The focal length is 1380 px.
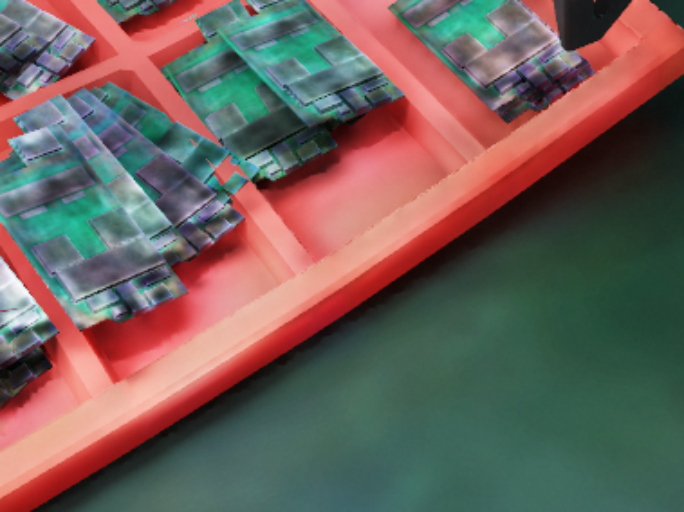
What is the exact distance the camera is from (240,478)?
1.406 feet

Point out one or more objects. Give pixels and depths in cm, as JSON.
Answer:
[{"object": "green circuit board", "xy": [459, 17], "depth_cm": 51.2}]

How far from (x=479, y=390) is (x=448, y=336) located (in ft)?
0.078

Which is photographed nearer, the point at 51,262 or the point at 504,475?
the point at 504,475

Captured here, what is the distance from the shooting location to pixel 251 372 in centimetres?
45.0

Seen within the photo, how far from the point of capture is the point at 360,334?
45.9 cm

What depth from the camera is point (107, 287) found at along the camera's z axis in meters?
0.446

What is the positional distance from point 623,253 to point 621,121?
6.4 cm

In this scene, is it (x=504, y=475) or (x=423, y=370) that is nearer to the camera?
(x=504, y=475)

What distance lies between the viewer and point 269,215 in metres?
0.473

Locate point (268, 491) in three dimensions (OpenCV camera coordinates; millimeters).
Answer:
(-22, 72, 425)

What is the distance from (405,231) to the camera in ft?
1.491

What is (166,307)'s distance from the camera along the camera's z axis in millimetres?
467

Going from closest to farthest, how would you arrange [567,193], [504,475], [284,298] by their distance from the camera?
[504,475]
[284,298]
[567,193]

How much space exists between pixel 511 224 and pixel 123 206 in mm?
134

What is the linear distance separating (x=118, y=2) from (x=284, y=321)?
0.171 m

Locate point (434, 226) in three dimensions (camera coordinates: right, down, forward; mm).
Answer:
(31, -10, 457)

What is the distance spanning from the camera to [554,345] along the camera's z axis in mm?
447
